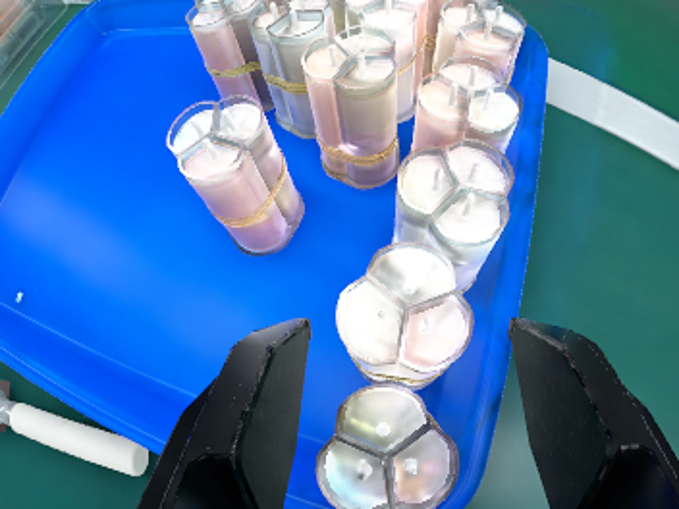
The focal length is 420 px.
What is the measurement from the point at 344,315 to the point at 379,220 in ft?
0.266

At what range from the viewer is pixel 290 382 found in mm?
82

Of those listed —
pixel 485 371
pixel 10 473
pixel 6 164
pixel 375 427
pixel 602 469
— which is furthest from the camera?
pixel 6 164

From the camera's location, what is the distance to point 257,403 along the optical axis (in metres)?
0.061

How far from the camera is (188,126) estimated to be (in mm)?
137

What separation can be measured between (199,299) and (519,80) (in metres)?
0.184

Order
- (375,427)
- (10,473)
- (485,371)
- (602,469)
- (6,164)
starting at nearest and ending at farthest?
(602,469)
(375,427)
(485,371)
(10,473)
(6,164)

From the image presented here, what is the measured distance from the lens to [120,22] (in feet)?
0.855

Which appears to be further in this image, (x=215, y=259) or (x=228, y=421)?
(x=215, y=259)

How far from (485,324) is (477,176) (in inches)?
2.12

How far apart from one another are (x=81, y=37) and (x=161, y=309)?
0.779ft

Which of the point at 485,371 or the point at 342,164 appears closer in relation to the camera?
the point at 485,371

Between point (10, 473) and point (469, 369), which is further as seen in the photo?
point (10, 473)

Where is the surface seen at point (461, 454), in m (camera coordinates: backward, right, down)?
(-0.122, 0.039, 0.065)

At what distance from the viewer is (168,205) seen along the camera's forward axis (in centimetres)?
19.8

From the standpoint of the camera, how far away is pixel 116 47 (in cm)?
25.7

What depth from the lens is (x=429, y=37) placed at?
175 mm

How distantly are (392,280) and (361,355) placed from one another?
0.073 feet

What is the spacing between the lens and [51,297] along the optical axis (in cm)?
18.9

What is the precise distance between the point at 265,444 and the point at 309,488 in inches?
3.03

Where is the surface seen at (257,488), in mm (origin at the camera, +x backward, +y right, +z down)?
(-57, -14, 36)

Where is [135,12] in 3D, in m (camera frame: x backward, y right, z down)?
(-0.251, -0.155, -0.179)

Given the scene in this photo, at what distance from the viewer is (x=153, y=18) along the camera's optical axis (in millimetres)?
252
